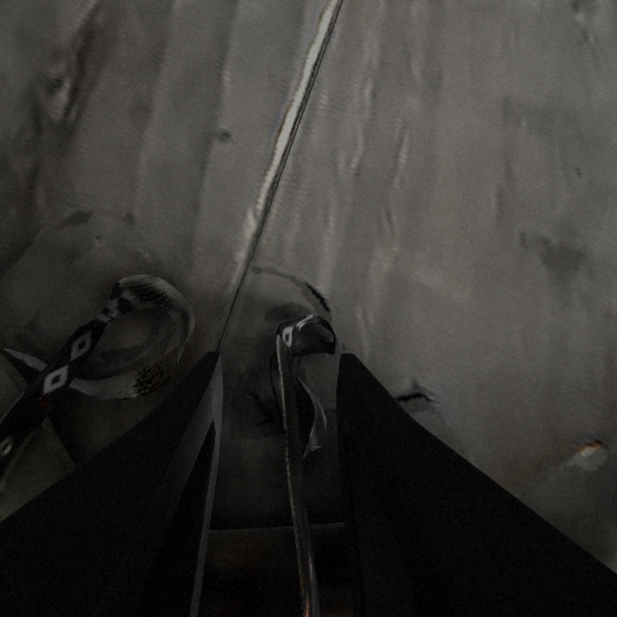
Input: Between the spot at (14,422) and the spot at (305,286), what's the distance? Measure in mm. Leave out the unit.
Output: 76
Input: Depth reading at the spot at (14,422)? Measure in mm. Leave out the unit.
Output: 110
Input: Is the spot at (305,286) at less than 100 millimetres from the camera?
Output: No.
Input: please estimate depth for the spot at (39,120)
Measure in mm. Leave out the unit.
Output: 146
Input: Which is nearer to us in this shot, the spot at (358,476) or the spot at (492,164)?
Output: spot at (358,476)
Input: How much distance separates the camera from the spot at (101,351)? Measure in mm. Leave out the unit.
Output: 136
